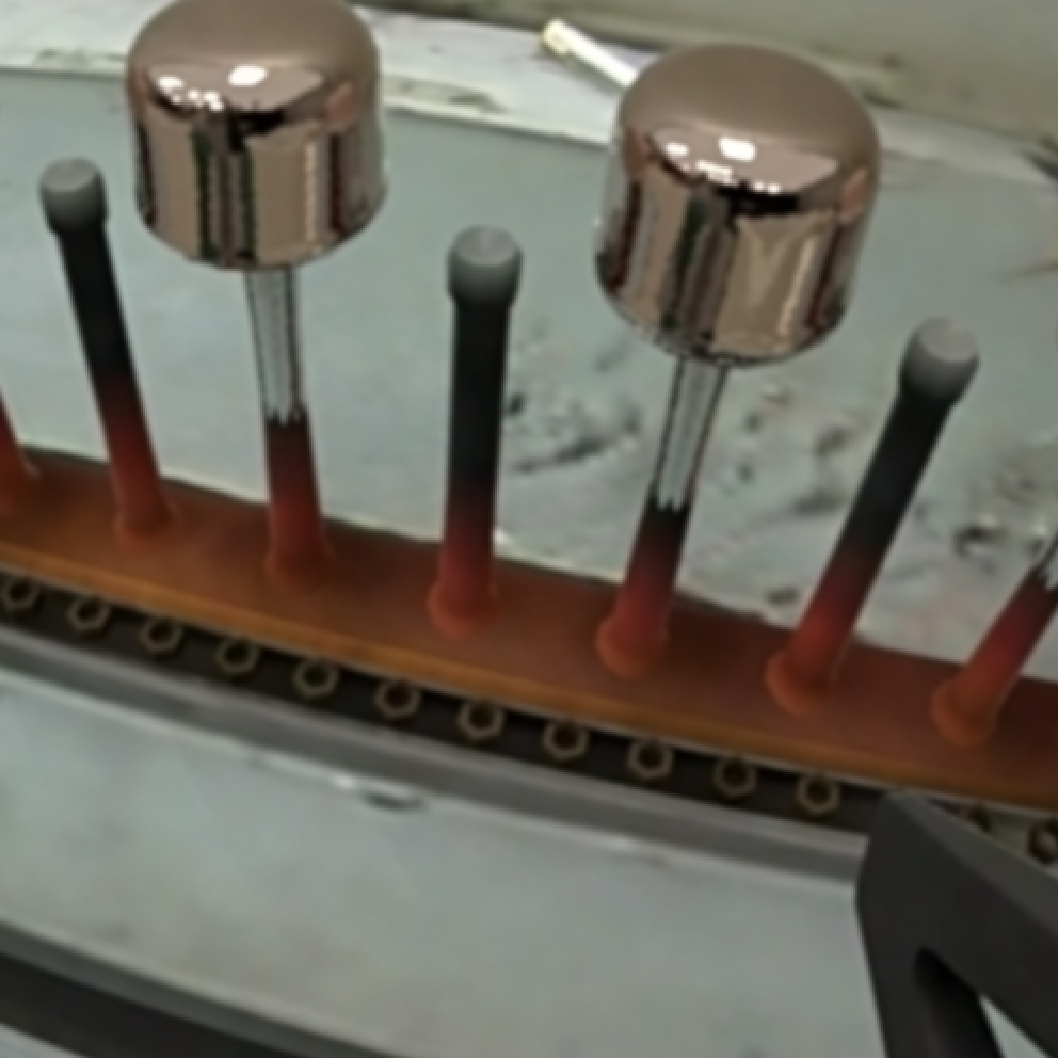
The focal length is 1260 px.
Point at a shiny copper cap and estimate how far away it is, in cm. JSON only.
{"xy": [267, 92], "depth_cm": 22.8}
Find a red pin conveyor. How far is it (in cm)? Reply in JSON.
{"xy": [896, 717], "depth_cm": 33.1}
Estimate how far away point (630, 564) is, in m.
0.32
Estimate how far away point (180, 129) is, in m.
0.23
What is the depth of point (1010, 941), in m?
0.08
